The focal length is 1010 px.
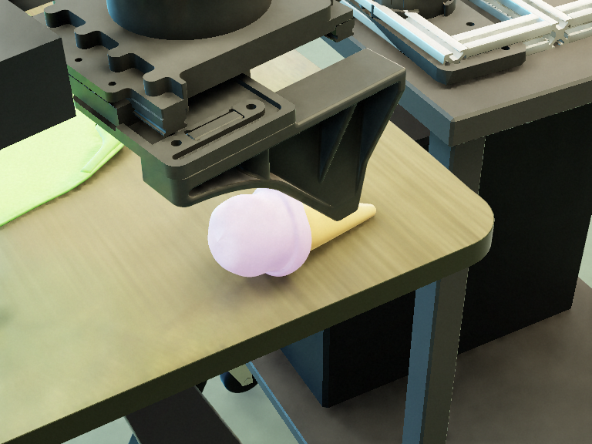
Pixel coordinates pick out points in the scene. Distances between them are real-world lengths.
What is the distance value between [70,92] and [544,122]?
2.729 feet

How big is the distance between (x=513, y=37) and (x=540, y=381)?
0.606 meters

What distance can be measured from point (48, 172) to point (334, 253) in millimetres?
156

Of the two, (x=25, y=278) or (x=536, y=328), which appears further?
(x=536, y=328)

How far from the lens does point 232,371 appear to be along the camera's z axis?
4.301 ft

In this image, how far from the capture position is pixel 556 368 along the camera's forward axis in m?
1.189

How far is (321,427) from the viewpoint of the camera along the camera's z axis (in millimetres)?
1119

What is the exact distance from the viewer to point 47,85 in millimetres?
271

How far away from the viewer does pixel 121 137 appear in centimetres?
31.9

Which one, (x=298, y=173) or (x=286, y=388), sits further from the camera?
(x=286, y=388)

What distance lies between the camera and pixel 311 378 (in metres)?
1.143

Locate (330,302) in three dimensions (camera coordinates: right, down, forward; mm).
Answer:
(15, 35, 434)

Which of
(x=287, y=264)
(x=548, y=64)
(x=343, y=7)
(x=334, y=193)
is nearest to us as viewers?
(x=343, y=7)

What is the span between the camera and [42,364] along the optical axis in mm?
405

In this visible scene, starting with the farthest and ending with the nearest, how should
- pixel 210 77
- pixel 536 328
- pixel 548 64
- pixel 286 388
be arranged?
1. pixel 536 328
2. pixel 286 388
3. pixel 548 64
4. pixel 210 77

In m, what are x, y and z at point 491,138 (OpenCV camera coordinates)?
(0.198, -0.085, 1.016)

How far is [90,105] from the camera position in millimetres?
331

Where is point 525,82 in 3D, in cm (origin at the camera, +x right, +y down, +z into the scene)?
(15.0, -9.1, 66.0)

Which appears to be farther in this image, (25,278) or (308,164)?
(25,278)

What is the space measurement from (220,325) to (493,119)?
291 mm

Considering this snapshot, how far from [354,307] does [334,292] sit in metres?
0.012

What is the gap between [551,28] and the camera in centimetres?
68.5
